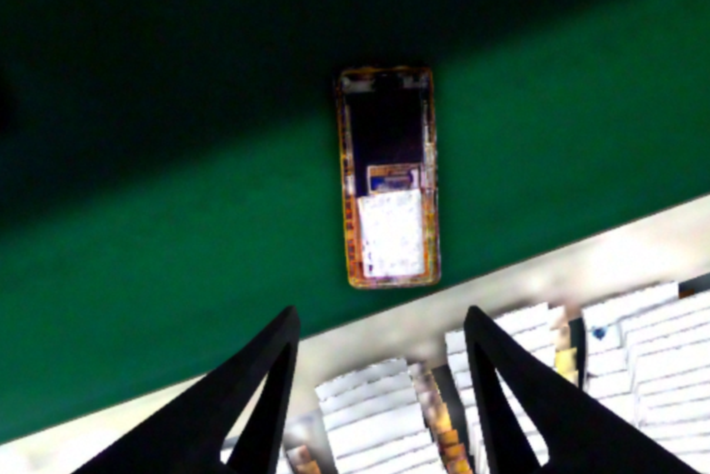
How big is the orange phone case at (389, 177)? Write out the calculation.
Actual span ≈ 12.5 cm
Endpoints: (380, 64), (399, 287)
Span in the image = √((399 − 380)² + (287 − 64)²) = 224 px
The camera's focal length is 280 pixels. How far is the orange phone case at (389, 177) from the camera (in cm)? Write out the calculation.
Depth = focal length × actual span / span in the image = 280 × 12.5 / 224 = 15.6 cm
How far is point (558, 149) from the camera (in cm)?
16.3
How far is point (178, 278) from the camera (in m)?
0.172
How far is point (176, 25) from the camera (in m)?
0.158
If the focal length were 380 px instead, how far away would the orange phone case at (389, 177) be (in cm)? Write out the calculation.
Depth = focal length × actual span / span in the image = 380 × 12.5 / 224 = 21.2 cm
